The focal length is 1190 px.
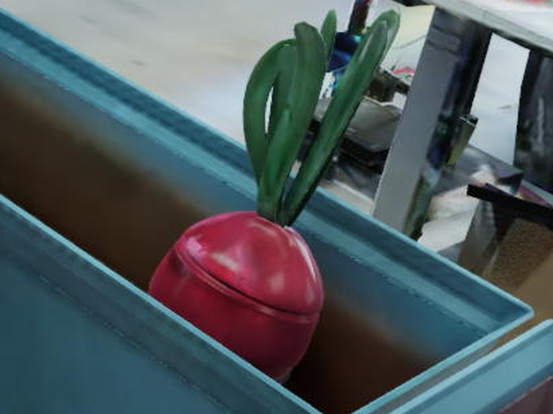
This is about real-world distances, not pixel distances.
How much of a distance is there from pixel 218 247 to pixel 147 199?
3.65 inches

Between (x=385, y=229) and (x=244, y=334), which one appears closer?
(x=244, y=334)

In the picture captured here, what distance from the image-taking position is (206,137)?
0.408 metres

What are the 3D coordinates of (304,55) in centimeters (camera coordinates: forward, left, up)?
(32.8, -0.8, 4.2)

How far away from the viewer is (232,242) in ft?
1.095

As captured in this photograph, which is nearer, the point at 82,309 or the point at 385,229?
the point at 82,309

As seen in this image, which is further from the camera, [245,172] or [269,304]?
[245,172]

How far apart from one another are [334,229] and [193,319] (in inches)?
2.71

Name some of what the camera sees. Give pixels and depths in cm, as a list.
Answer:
- red radish [249,299]: 32.9 cm

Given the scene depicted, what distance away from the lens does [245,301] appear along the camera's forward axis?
0.328 meters

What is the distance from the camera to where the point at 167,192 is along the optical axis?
41.4 centimetres

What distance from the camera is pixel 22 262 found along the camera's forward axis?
338 mm

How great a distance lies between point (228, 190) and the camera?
1.311 ft

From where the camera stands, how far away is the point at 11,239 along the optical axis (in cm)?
33.5

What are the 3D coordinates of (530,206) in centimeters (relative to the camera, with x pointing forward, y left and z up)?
(151.2, -32.6, 0.1)

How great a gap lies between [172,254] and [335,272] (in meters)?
0.059

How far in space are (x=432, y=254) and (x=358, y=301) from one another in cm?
2.9

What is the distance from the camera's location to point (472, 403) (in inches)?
11.80
